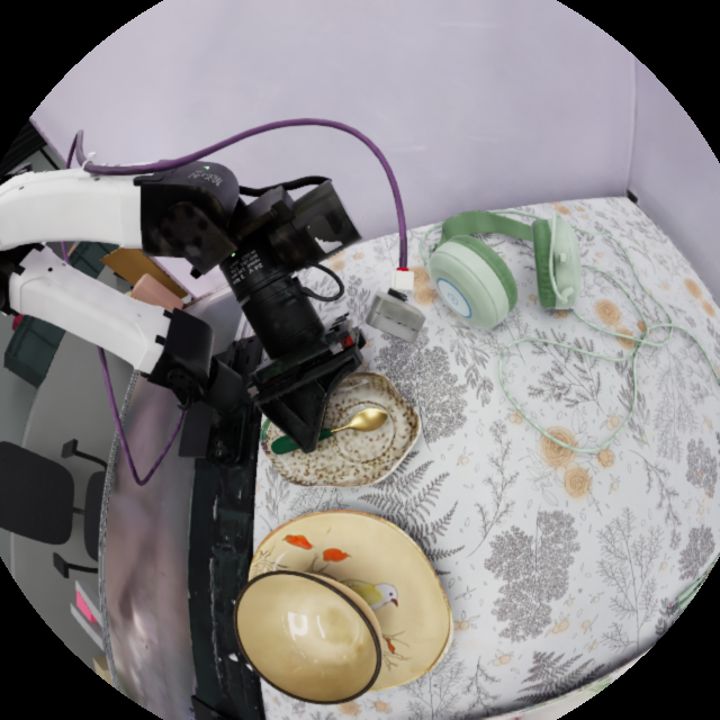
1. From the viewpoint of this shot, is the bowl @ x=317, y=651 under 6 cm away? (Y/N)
N
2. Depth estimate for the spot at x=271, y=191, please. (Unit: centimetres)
The camera sees the spot at x=271, y=191 at a depth of 19.1 cm.
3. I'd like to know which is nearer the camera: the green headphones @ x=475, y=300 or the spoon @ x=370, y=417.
Of the two, the green headphones @ x=475, y=300 and the spoon @ x=370, y=417, the one nearest the camera is the green headphones.
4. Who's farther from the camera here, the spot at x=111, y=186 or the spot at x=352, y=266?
Of the pair the spot at x=111, y=186 and the spot at x=352, y=266, the one farther out is the spot at x=352, y=266.
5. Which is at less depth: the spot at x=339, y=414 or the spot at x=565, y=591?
The nearer to the camera, of the spot at x=339, y=414 and the spot at x=565, y=591, is the spot at x=565, y=591.
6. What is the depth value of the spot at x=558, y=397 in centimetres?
From where the picture was taken, the spot at x=558, y=397 is about 23.1 cm away.
